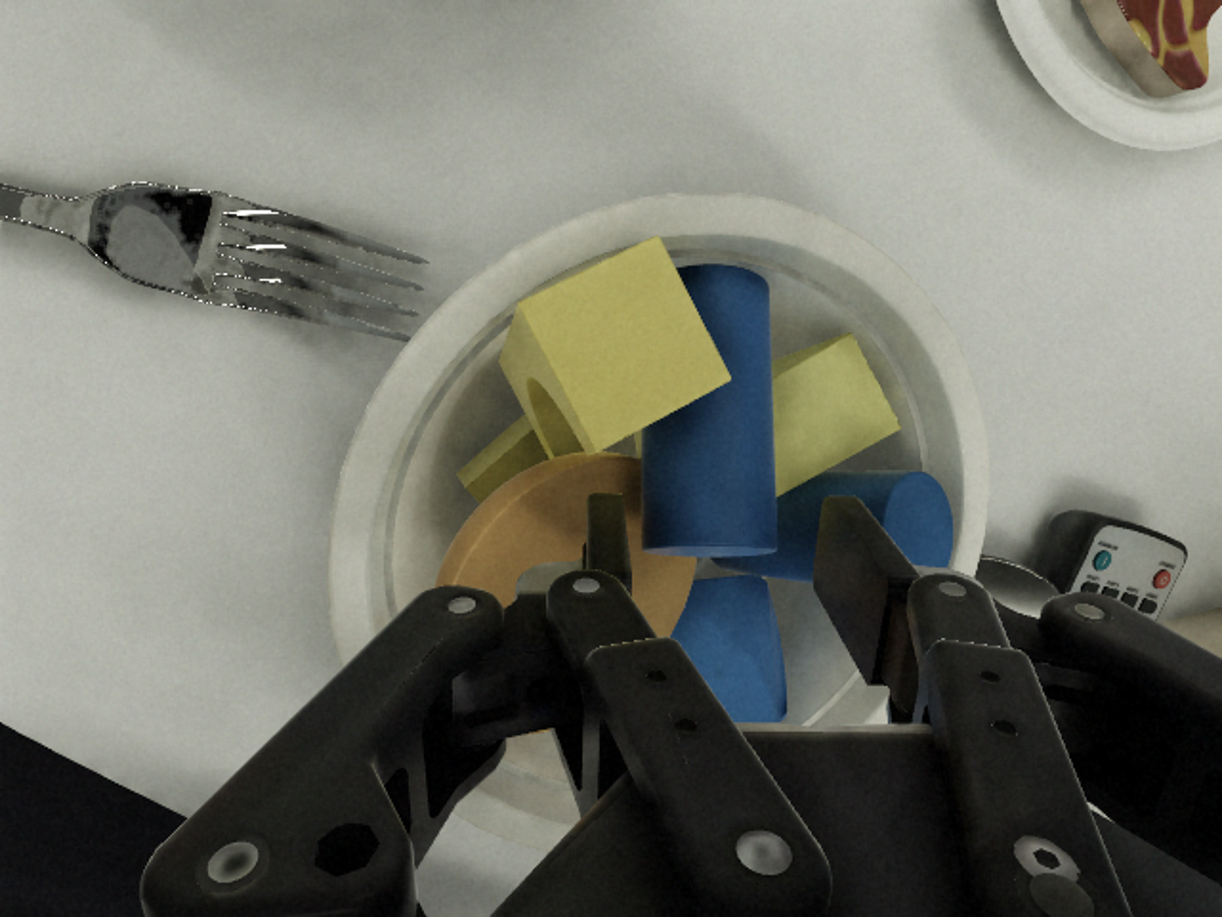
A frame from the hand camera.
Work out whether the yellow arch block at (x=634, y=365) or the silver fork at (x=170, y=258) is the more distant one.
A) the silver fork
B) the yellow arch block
A)
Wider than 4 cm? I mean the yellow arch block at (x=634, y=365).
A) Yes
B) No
B)
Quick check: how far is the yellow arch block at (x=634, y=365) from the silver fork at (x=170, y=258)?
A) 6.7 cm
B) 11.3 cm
B)
